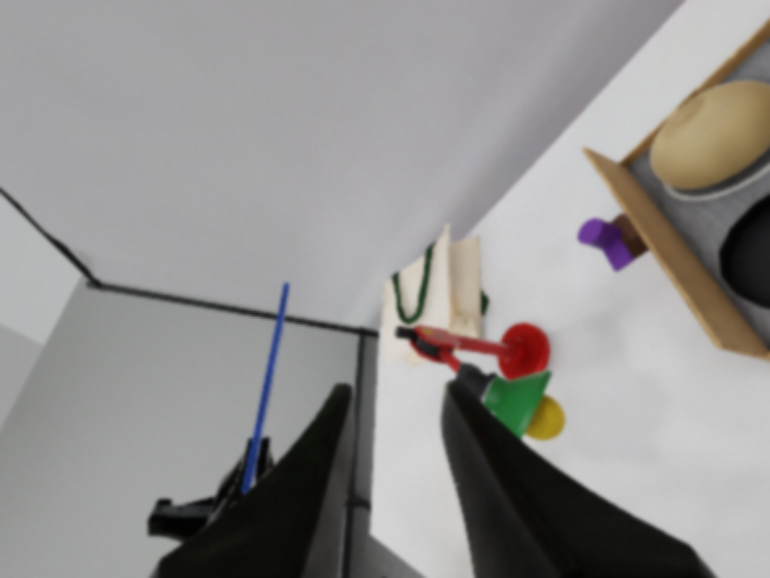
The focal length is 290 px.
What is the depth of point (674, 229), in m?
0.252
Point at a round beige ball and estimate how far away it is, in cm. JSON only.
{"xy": [733, 116], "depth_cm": 19.4}
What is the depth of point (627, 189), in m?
0.262
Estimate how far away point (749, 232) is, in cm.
22.0
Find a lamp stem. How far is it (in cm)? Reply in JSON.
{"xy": [427, 345], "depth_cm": 33.5}
